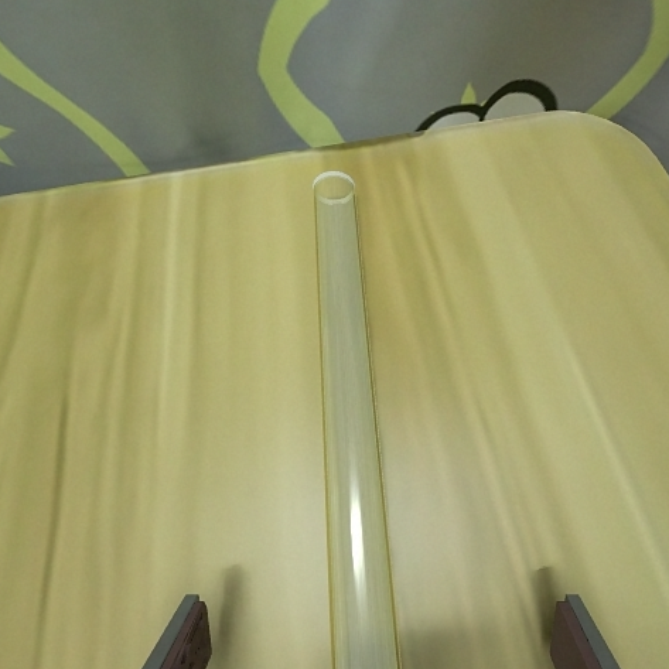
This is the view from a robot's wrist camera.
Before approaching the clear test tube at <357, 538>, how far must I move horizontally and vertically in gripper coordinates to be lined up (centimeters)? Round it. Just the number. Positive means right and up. -1, +2
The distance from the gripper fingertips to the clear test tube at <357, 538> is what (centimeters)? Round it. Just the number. 2
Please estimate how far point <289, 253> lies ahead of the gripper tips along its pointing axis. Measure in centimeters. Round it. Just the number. 10
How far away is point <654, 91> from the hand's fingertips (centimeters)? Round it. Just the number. 25
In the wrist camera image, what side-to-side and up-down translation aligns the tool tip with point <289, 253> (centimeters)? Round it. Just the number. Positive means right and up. -4, +10
